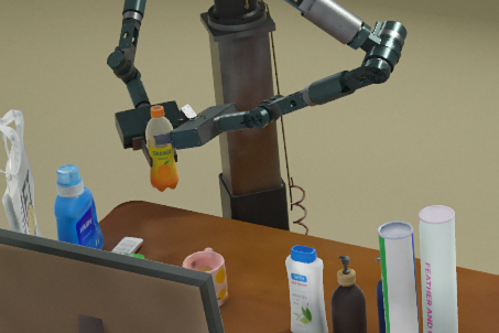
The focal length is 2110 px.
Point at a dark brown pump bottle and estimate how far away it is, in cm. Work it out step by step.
Position in the image: (351, 314)
Opposite edges: (330, 303), (365, 301)
Size in the image = sqrt((365 - 330)^2 + (303 - 301)^2) = 35 px
Actual size: about 7.3 cm
Depth = focal length * actual size / size in the image = 2110 * 7.3 / 35 = 440.1 cm
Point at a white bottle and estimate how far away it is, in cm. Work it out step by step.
Position in the image: (306, 264)
Opposite edges: (289, 293), (322, 290)
Size in the image = sqrt((322 - 289)^2 + (293 - 290)^2) = 33 px
Actual size: about 7.3 cm
Depth = focal length * actual size / size in the image = 2110 * 7.3 / 33 = 466.8 cm
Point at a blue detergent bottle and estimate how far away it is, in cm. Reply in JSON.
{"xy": [68, 212], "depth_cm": 486.4}
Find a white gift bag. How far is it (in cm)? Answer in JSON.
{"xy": [20, 168], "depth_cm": 470.9}
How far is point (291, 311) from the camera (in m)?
4.570
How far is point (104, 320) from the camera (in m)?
4.393
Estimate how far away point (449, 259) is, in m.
4.187
